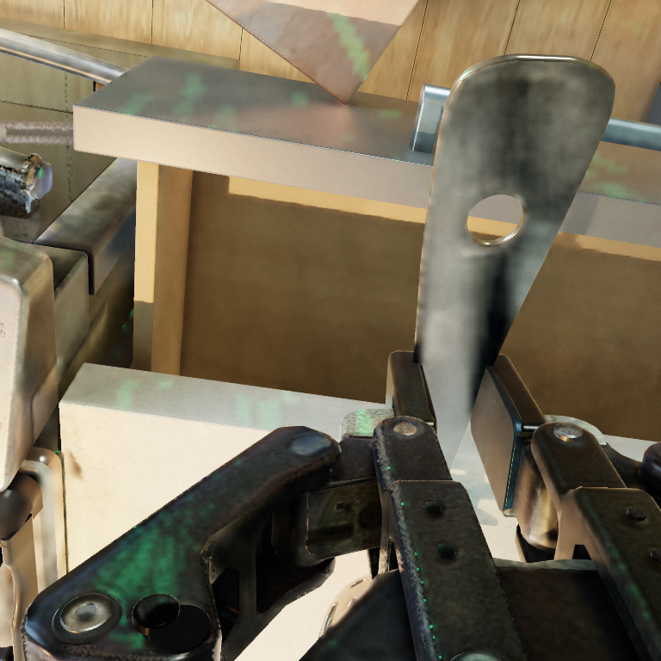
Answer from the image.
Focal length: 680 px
is the metal utensil at (531, 103) further away than 200 millimeters from cam
A) Yes
B) No
Answer: B
Checking: how far is the spot at (472, 484) from my camera right now?
A) 378 millimeters
B) 601 millimeters
Answer: A
How far would I have to move to get from the spot at (364, 240) to the spot at (512, 108) in a straight line?
A) 782 millimeters
B) 1518 millimeters
C) 403 millimeters
Answer: C
What's the camera depth reading for the spot at (468, 37)?
A) 569 millimeters
B) 1094 millimeters
Answer: B
What's the camera's distance to the spot at (512, 108)?
A) 104 millimeters
B) 148 millimeters
Answer: A
